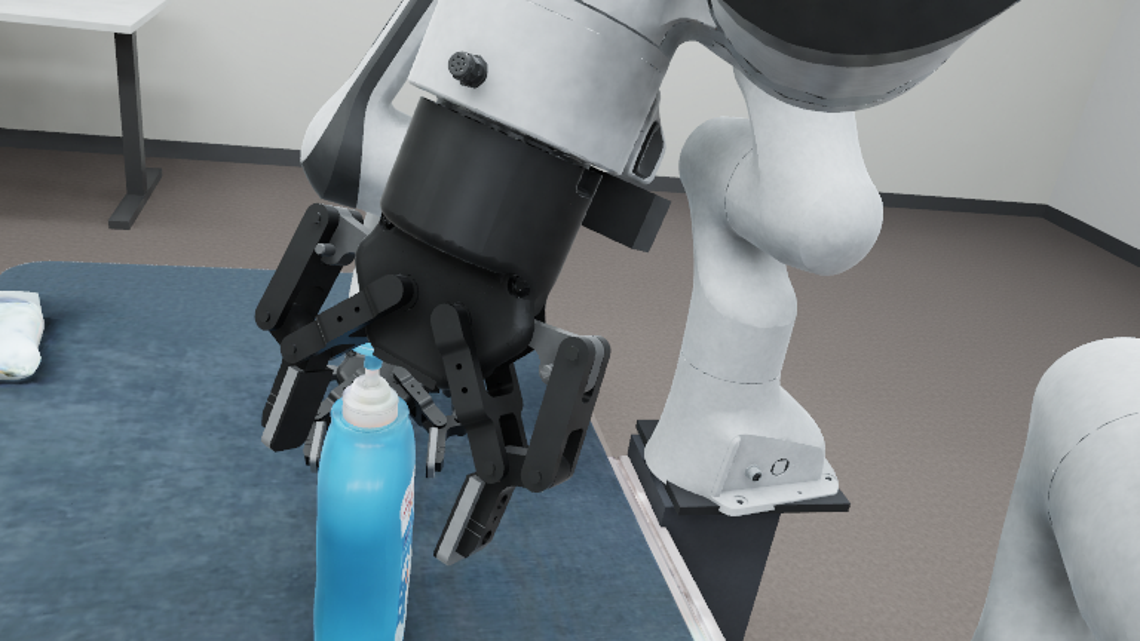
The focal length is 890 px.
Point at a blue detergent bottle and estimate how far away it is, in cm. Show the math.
Pixel: (368, 574)
Edge pixels: (317, 491), (413, 494)
Size in pixels = √((413 − 317)² + (494 − 491)²) = 96 px
True size ≈ 6.9 cm
Depth = focal length × true size ÷ size in pixels = 890 × 6.9 ÷ 96 = 64.0 cm
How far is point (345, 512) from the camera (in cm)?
58.7
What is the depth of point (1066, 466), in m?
0.45
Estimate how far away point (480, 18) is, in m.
0.30
